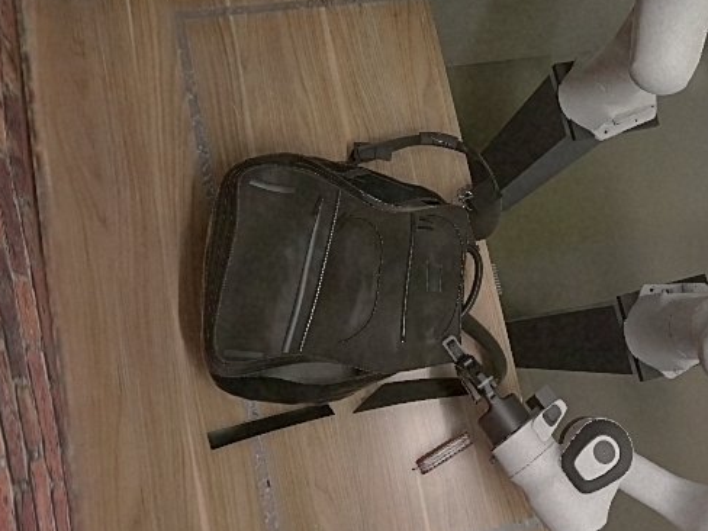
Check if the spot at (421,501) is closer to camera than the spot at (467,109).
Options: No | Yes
Yes
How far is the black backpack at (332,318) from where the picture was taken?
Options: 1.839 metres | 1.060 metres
1.060 metres
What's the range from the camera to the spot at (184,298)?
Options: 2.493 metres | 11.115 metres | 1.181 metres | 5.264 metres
1.181 metres
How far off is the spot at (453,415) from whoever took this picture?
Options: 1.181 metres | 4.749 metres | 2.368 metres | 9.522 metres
1.181 metres
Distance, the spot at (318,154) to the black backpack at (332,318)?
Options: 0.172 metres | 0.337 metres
0.337 metres
